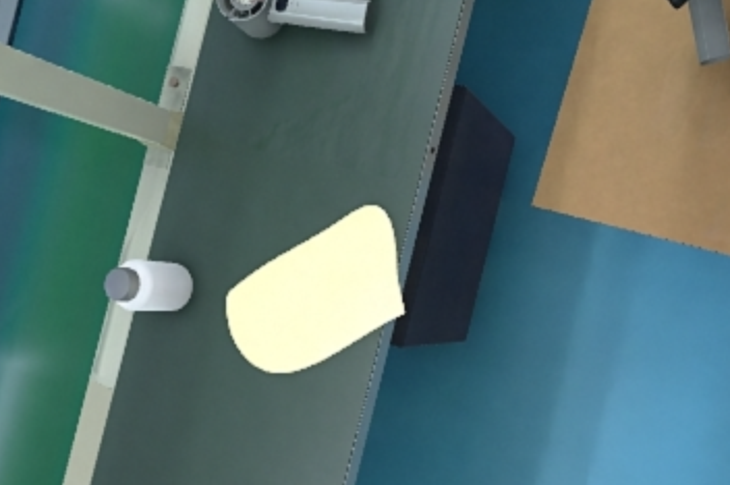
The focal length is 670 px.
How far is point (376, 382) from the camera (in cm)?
67.7
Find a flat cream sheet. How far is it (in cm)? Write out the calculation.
Pixel: (299, 289)
Edge pixels: (293, 248), (348, 343)
Apparent size = √((348 - 293)² + (343 - 248)²) = 110 px
Physical size ≈ 11.6 cm
Distance = focal length × physical size / apparent size = 670 × 11.6 / 110 = 70.7 cm
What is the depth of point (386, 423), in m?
1.425
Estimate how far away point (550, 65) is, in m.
1.373
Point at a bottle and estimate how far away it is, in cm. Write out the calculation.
Pixel: (125, 284)
Edge pixels: (103, 284), (192, 284)
Apparent size = 192 - 103 = 89 px
Physical size ≈ 9.2 cm
Distance = focal length × physical size / apparent size = 670 × 9.2 / 89 = 69.3 cm
